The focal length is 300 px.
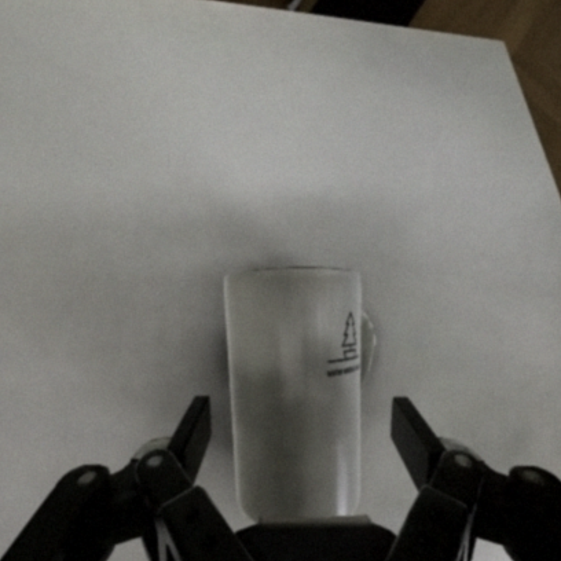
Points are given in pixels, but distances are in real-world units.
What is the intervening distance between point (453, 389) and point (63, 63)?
401 mm

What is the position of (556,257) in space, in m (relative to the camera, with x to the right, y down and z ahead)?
(0.295, -0.026, 0.316)

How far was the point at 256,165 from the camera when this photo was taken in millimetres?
249

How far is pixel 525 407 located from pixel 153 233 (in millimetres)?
348

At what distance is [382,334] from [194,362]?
0.148 metres

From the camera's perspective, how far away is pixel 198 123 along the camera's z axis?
0.243m

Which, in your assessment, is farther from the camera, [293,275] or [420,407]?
[420,407]

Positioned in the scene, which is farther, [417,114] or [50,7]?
[417,114]

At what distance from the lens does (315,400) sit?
149 millimetres

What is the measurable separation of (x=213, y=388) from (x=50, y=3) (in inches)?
12.58

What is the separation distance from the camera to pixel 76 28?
232mm

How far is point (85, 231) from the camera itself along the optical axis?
208mm

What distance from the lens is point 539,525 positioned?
9.0 centimetres

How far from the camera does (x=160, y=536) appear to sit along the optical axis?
83 millimetres

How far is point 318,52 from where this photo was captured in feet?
0.943

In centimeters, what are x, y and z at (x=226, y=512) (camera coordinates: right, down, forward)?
(-3.4, 14.6, 20.0)

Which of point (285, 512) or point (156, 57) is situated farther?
point (156, 57)
